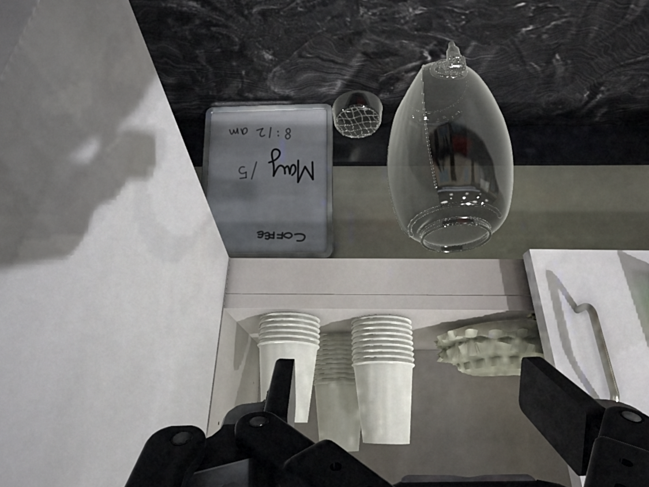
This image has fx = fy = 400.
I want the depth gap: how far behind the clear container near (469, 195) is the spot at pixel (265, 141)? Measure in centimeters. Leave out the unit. 24.9
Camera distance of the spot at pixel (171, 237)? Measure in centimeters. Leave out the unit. 29.5
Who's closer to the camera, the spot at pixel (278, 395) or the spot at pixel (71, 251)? spot at pixel (278, 395)
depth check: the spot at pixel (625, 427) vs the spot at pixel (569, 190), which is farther spot at pixel (569, 190)
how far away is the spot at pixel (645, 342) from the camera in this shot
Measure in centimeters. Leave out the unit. 44.2
